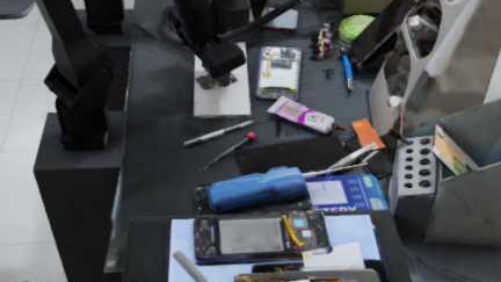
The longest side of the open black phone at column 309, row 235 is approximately 16.5 centimetres.
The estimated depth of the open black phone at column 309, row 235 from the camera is 81.2 centimetres.
